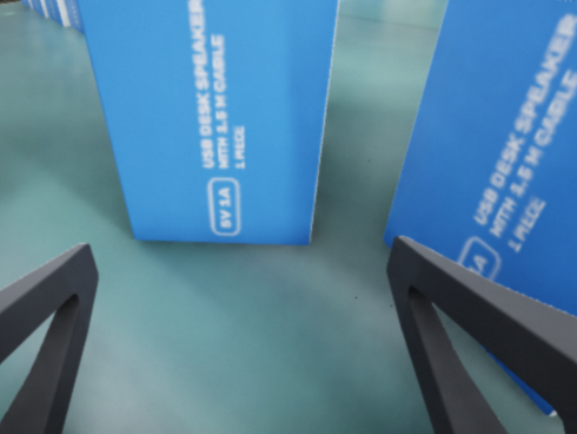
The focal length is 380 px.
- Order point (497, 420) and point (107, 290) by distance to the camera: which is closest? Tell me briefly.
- Closer: point (497, 420)
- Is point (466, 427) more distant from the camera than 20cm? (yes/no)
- no
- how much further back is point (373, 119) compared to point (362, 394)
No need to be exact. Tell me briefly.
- by 16cm
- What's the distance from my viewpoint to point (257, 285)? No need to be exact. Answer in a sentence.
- Point (257, 285) sits about 16cm away.
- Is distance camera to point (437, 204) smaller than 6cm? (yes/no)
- no
